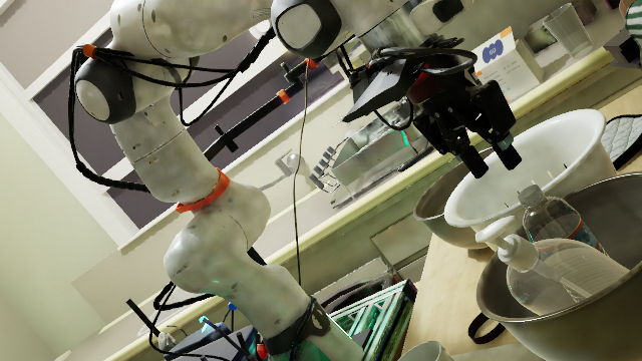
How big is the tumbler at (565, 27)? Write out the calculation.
True size ~ 14.3 cm
Edges: (555, 11), (584, 54)
Apparent size = sqrt((584 - 555)**2 + (54 - 11)**2) = 52 px
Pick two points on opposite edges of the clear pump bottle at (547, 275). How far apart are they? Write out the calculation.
True size ~ 9.7 cm
Edges: (511, 294), (599, 250)
Apparent size = sqrt((599 - 511)**2 + (294 - 250)**2) = 98 px
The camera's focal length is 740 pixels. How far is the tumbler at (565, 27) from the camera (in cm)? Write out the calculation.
Depth = focal length * true size / apparent size = 740 * 14.3 / 52 = 203.5 cm
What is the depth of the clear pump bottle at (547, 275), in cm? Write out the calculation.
Depth = focal length * true size / apparent size = 740 * 9.7 / 98 = 73.2 cm
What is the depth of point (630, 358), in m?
0.764
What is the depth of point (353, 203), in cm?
225.9
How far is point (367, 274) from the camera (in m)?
2.281
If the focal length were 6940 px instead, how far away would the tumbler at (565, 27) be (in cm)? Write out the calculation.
Depth = focal length * true size / apparent size = 6940 * 14.3 / 52 = 1908.5 cm
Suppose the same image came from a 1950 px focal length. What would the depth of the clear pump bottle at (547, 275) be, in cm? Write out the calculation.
Depth = focal length * true size / apparent size = 1950 * 9.7 / 98 = 193.0 cm
